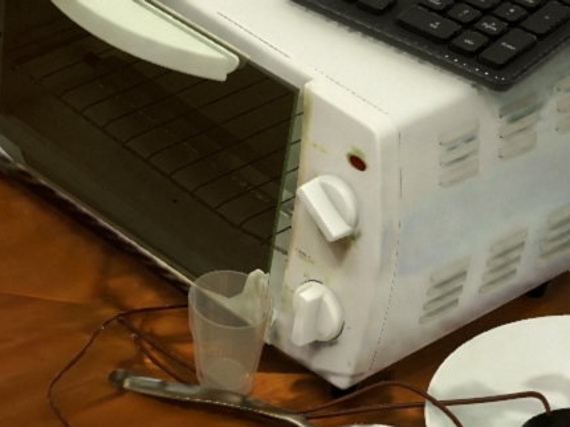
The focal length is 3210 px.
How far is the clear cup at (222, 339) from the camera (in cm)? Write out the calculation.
Real size ≈ 7.0 cm
Opposite edges: (213, 388), (237, 271)
Apparent size = √((237 − 213)² + (388 − 271)²) = 119 px
Distance = focal length × real size / apparent size = 3210 × 7.0 / 119 = 188.8 cm
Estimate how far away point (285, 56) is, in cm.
182.9
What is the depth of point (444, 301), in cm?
189.3
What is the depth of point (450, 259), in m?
1.875
